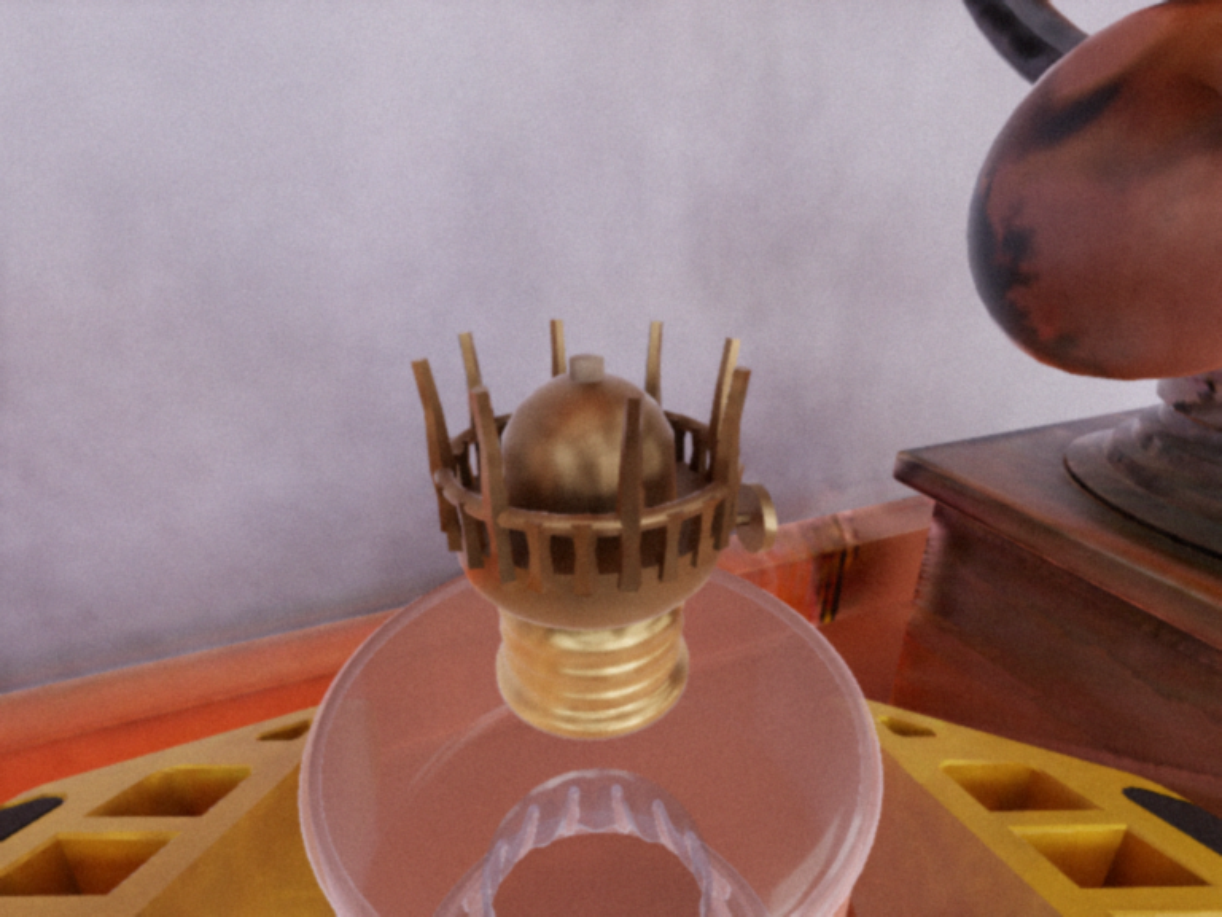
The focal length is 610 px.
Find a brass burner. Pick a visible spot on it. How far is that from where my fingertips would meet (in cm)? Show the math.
Where the fingertips would meet: pixel (595, 726), depth ≈ 9.3 cm
Brass burner: pixel (544, 502), depth ≈ 5.8 cm
Ahead = object depth − fingertip depth = 5.8 − 9.3 = -3.5 cm
Right of the fingertips ≈ -0.4 cm
Down from the fingertips ≈ -3.6 cm
Straight-line distance = √(ahead² + right² + down²) = √((-3.5)² + (-0.4)² + (-3.6)²) = 5.0 cm
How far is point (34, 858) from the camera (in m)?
0.054
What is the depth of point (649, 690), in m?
0.067
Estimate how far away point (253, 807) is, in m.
0.061
